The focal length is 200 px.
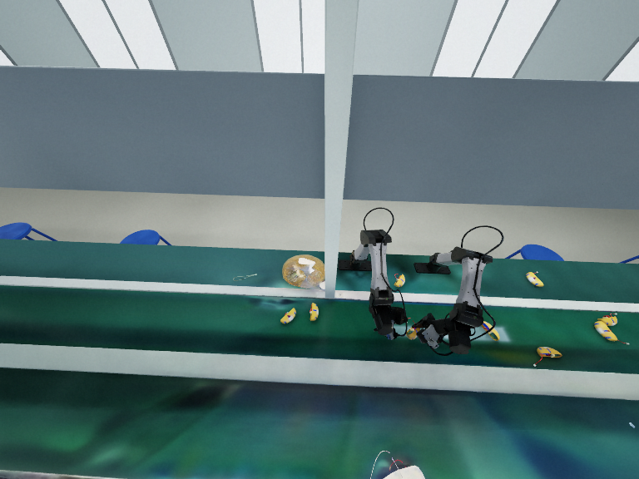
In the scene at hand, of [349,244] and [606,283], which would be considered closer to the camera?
[606,283]

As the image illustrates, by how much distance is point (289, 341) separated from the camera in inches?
36.19

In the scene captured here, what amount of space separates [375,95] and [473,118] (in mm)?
230

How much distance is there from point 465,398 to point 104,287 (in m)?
1.81

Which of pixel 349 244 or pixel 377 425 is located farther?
pixel 349 244

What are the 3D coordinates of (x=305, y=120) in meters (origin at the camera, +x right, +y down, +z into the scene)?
(-0.032, -0.275, 0.459)

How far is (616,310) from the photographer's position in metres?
1.03

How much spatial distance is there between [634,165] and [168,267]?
1.86 m

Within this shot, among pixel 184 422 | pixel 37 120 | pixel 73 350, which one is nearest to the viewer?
pixel 37 120

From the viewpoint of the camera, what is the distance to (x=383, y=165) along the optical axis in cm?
53.0

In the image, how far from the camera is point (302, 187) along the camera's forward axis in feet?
1.94

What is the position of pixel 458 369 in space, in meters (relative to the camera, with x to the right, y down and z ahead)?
(0.595, 0.556, 0.845)

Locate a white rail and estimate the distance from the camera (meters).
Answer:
(86, 284), 1.083 meters

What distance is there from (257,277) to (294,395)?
1.938ft

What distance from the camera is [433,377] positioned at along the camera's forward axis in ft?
2.70

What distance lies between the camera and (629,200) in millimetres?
583

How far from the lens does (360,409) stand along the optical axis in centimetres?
76.2

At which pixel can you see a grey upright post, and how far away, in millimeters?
(334, 25), 311 millimeters

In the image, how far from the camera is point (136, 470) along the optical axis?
0.65 metres
